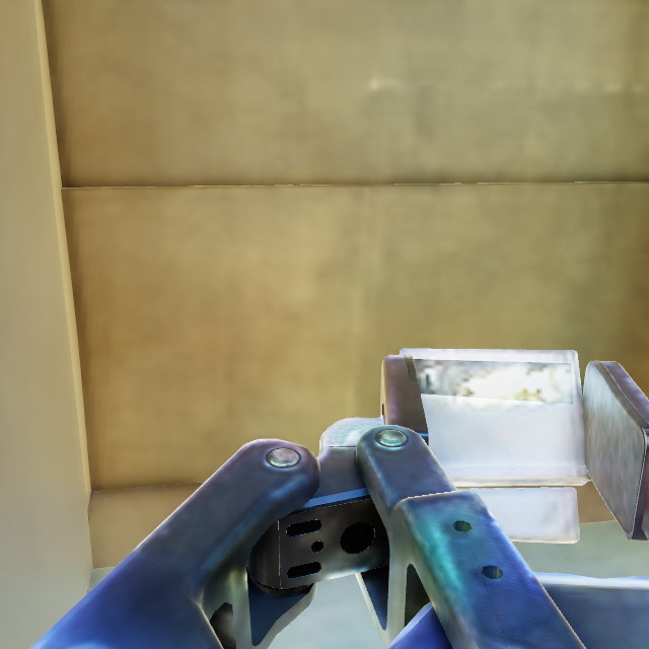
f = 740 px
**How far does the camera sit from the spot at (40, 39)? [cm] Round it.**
Roughly 32 centimetres from the viewpoint.

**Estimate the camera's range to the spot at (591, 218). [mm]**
Around 411 millimetres.

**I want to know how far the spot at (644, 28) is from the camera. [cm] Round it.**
The spot at (644, 28) sits about 38 centimetres away.

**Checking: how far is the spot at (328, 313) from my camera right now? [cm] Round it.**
That's 40 centimetres.

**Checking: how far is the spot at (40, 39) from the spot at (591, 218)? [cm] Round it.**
Close to 29 centimetres.

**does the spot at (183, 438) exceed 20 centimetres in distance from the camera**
yep

